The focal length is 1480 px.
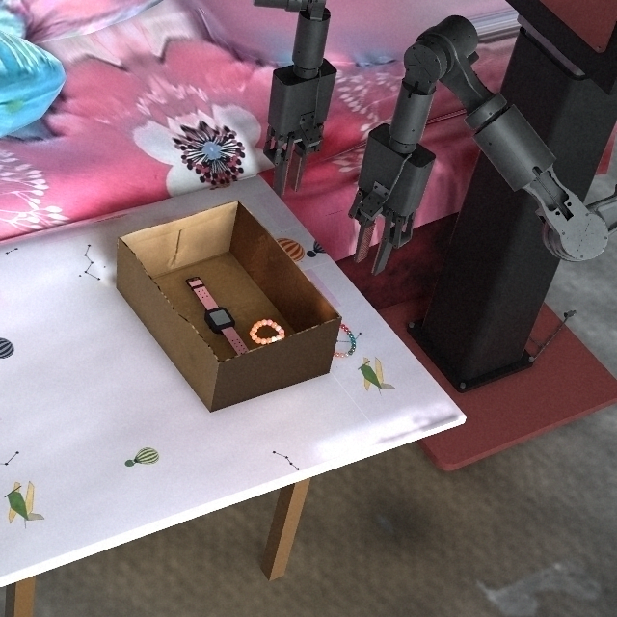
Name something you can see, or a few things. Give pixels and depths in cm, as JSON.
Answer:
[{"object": "brown cardboard box", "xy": [207, 249], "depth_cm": 244.4}]

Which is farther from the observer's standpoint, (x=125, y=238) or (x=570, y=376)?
(x=570, y=376)

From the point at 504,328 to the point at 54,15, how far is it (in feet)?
3.371

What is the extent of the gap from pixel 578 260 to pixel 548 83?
496mm

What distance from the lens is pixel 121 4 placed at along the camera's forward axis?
280.9 cm

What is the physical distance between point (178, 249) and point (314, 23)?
1.519 ft

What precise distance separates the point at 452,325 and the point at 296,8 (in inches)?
36.97

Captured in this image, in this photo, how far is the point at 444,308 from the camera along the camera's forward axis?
288.1 cm

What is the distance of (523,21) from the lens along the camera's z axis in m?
2.451

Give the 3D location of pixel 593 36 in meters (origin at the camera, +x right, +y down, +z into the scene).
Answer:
(0.446, -0.427, 2.317)

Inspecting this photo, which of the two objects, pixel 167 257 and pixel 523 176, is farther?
pixel 167 257

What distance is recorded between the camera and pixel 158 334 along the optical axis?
2291 mm

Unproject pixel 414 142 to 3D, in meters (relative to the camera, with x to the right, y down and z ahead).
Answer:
(0.145, -0.228, 2.030)

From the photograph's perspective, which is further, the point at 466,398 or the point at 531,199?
the point at 466,398

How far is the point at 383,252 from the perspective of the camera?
2.169 meters

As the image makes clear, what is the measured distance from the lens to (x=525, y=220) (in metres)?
2.611

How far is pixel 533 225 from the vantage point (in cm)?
263.2

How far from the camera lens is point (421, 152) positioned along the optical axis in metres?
2.055
